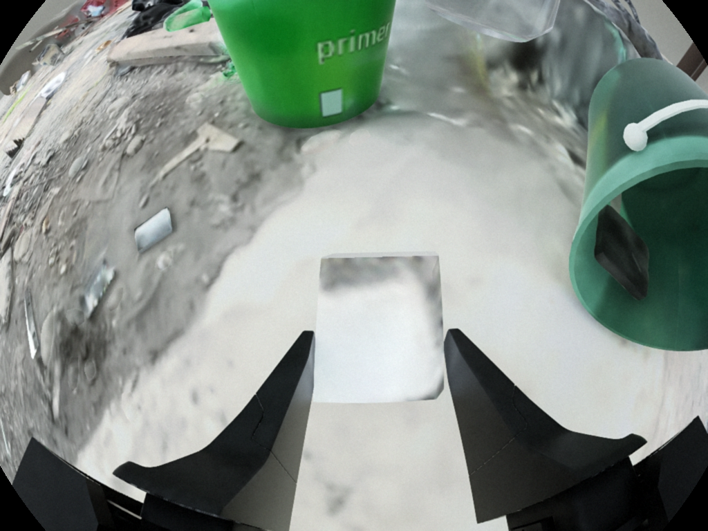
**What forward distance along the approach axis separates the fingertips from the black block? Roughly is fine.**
7 centimetres

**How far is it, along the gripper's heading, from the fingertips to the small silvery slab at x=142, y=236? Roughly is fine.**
14 centimetres

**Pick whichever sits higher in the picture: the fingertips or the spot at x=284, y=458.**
the fingertips

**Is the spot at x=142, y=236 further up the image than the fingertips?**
yes

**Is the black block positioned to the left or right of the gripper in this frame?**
right

